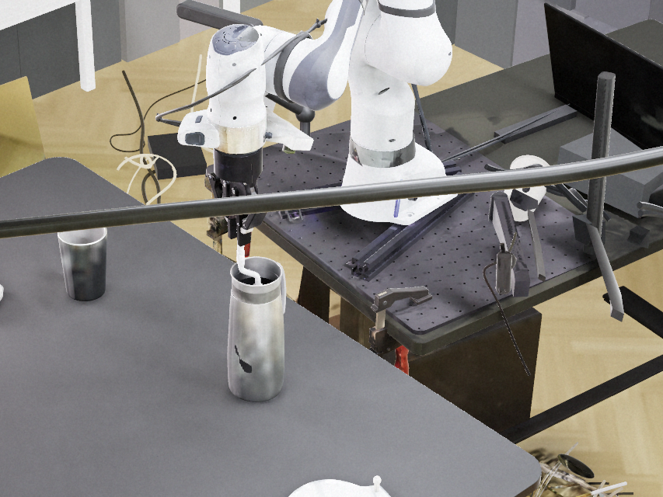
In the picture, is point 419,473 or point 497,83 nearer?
point 419,473

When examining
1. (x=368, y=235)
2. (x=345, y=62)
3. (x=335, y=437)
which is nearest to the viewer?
(x=345, y=62)

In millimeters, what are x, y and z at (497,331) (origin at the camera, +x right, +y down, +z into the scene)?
(351, 176, 3716)

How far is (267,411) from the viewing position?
2854 millimetres

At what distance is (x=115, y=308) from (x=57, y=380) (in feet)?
0.713

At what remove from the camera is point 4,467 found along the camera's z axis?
2725 mm

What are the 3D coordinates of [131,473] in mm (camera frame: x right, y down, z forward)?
(-308, 347, 2722)

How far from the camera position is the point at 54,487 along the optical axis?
2.691 m

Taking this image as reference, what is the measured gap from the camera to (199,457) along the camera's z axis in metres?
2.756

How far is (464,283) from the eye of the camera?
10.141ft

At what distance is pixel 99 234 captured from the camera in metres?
3.088

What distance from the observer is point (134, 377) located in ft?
9.577

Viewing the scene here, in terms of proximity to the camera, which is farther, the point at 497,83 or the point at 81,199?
the point at 497,83

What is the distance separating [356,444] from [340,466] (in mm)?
58

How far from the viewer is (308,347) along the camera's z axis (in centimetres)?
300.0

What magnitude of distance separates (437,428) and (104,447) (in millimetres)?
531

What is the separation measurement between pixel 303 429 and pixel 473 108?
1044mm

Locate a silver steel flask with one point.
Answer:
[252, 324]
